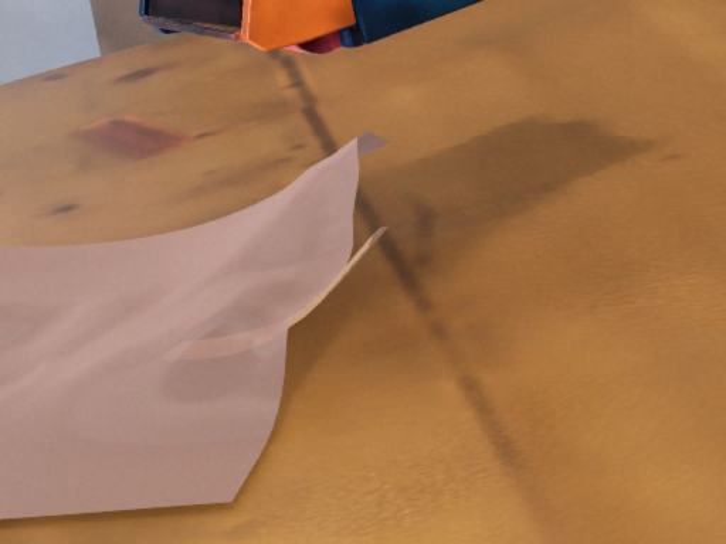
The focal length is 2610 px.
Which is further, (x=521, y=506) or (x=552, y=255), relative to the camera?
(x=552, y=255)

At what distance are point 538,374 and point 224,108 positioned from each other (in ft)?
0.988

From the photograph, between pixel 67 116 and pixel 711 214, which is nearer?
pixel 711 214

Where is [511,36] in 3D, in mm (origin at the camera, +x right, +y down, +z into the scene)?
(52, -83, 912)

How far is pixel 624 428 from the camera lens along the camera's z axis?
0.578m

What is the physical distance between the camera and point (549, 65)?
2.843 feet

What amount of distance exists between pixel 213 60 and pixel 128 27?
25.9cm

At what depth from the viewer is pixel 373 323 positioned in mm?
670

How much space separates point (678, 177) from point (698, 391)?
154mm

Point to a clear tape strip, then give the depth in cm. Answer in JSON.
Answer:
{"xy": [369, 244], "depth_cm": 64.7}

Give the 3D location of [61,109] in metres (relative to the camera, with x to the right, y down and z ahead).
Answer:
(-0.108, -0.058, 0.933)

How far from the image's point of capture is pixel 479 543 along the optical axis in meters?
0.538

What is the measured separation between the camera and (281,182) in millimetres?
801

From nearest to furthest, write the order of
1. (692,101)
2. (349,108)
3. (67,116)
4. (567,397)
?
(567,397), (692,101), (349,108), (67,116)

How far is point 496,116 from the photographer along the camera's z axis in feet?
2.699

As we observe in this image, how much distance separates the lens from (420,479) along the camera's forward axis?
573 millimetres

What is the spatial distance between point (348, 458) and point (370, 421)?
0.065 ft

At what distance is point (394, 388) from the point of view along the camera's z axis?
0.625 metres
